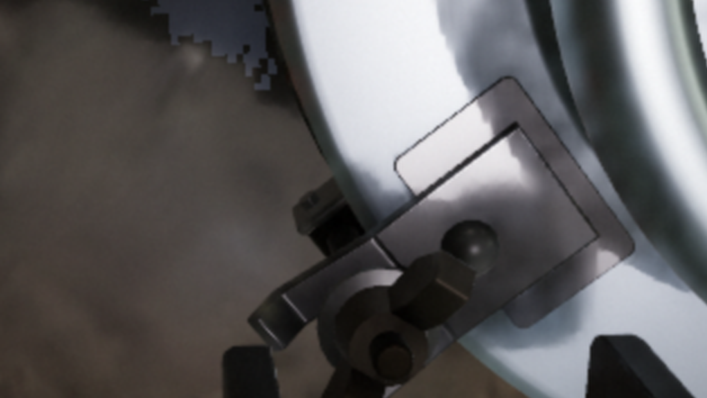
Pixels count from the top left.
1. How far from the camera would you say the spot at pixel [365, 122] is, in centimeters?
20.4 cm
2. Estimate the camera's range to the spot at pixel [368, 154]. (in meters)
0.205 m
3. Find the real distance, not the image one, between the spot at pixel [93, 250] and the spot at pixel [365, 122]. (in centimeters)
45.7 cm
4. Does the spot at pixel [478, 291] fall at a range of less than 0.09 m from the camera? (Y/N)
N
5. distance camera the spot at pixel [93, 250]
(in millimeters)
639 mm
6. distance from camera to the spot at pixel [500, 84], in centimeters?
20.3 cm
